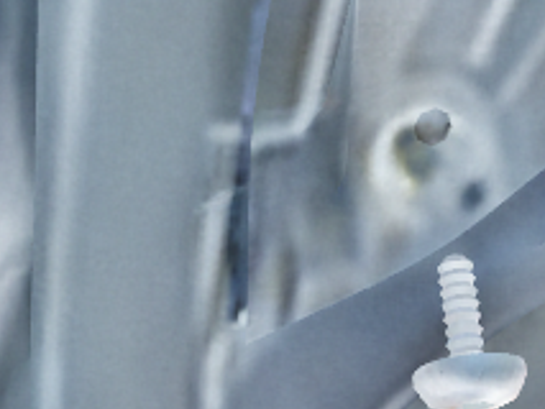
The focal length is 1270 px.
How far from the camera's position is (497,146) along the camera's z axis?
127 mm

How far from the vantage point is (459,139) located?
0.13 m

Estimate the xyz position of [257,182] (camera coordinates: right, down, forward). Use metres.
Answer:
(-0.001, -0.002, 0.121)

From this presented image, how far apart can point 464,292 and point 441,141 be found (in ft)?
0.05

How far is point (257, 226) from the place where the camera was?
4.82 inches

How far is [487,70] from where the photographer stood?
12.5cm

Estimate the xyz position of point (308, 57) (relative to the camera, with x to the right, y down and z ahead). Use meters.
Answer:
(0.003, -0.013, 0.113)

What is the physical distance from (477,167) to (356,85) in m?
0.01

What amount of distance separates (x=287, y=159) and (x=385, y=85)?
1.3cm

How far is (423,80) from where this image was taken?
0.12 meters

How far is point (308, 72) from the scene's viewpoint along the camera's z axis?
4.48 inches

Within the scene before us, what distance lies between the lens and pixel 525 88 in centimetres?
12.6

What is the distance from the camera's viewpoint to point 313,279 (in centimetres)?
12.6

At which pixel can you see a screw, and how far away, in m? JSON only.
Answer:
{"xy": [487, 387], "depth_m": 0.119}
